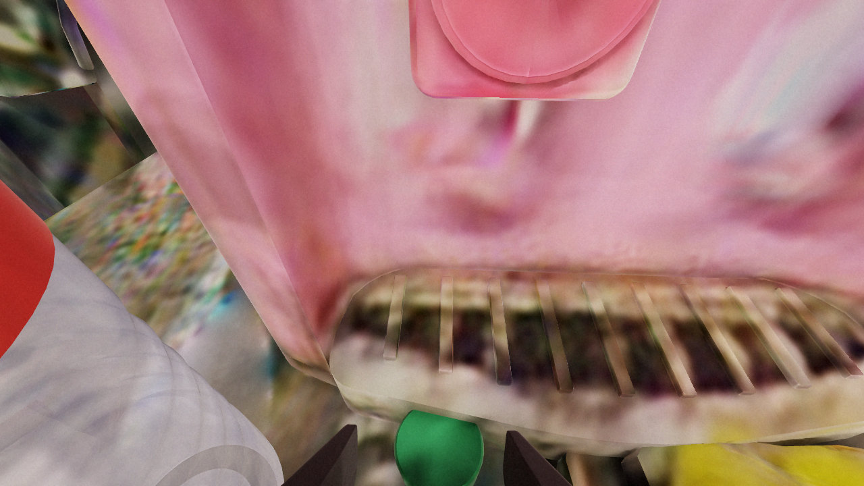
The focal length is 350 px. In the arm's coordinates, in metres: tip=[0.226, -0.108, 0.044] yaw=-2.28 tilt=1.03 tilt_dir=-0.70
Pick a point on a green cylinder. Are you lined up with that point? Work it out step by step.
Green cylinder: pixel (432, 447)
Going straight down, the gripper lands at: (431, 462)
Gap right in the picture ≈ 0.001 m
Gap up in the picture ≈ 0.005 m
Picture right, in the arm's axes = (cos(yaw), sin(yaw)) = (cos(-2.28), sin(-2.28)) = (-0.651, -0.759)
Picture up, in the arm's axes = (-sin(yaw), cos(yaw)) = (0.759, -0.651)
Move = gap right × picture right + gap up × picture up = 0.001 × (-0.651, -0.759) + 0.005 × (0.759, -0.651) = (0.003, -0.004) m
New position = tip + move = (0.226, -0.108) + (0.003, -0.004) = (0.229, -0.112) m
Length of the move = √(0.003² + (-0.004)²) = 0.005 m
Lined up (within 0.02 m)? 0.005 < 0.02, so yes
